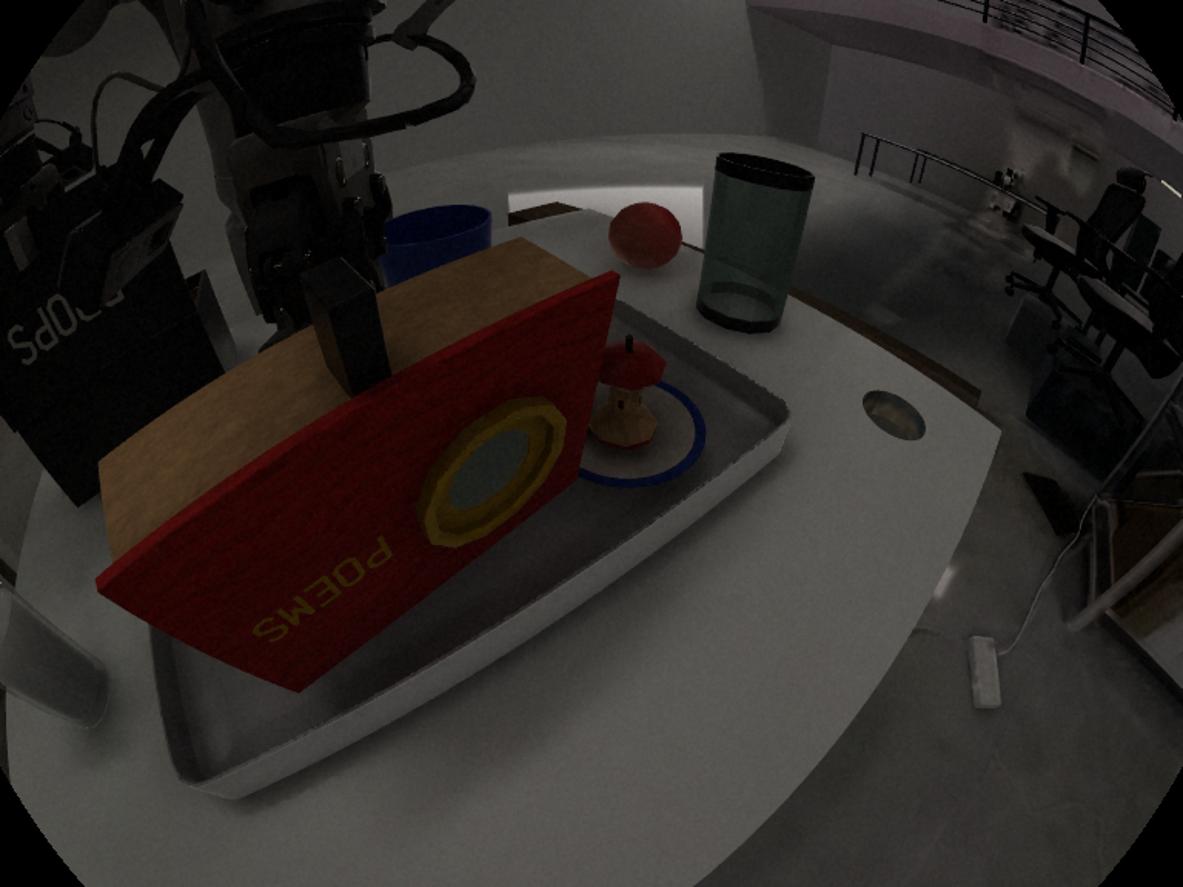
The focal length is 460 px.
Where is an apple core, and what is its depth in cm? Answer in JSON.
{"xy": [612, 424], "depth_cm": 26.0}
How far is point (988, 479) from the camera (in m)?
1.260
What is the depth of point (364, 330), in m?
0.086
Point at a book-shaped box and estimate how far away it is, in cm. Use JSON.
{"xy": [376, 416], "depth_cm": 9.9}
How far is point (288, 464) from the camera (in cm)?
8.5
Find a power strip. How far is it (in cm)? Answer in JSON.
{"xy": [985, 647], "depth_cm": 81.5}
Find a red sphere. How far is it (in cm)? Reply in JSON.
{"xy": [656, 245], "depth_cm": 42.8}
